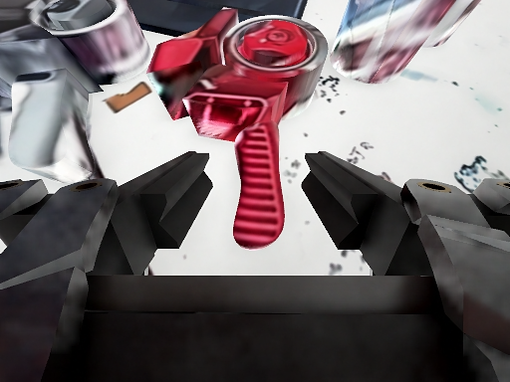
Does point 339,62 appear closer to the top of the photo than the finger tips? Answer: yes
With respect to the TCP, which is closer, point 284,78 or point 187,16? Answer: point 284,78
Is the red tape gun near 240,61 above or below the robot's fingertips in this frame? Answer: above
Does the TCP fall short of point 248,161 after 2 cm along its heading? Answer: yes
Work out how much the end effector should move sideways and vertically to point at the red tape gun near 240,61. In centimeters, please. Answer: left: 1.5, up: 7.3
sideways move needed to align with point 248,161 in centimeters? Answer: left: 0.6
